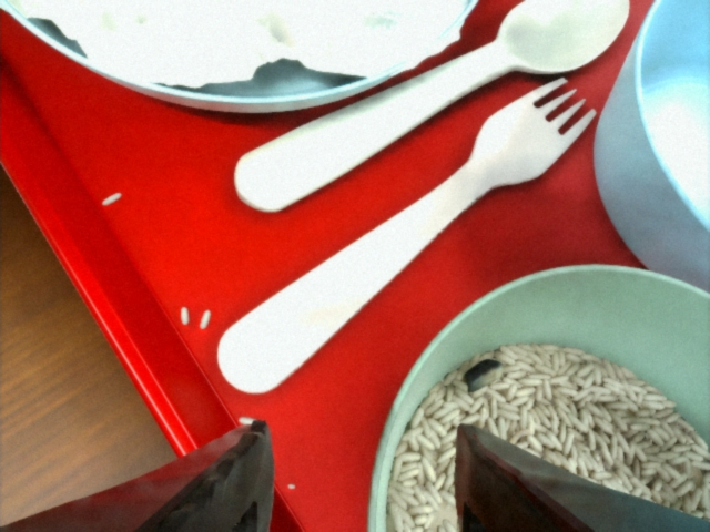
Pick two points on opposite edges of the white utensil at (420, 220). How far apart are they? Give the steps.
Actual size ~ 13.4 cm
Edge pixels: (225, 378), (546, 120)
Size in the image = sqrt((546 - 225)**2 + (378 - 120)**2) = 412 px
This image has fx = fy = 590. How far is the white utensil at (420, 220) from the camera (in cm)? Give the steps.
Distance from the camera = focal length * actual size / size in the image = 590 * 13.4 / 412 = 19.2 cm
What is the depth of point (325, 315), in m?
0.18
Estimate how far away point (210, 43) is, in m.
0.18
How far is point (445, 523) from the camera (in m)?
0.15
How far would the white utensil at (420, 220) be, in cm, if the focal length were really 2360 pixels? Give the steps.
Distance from the camera = focal length * actual size / size in the image = 2360 * 13.4 / 412 = 76.8 cm
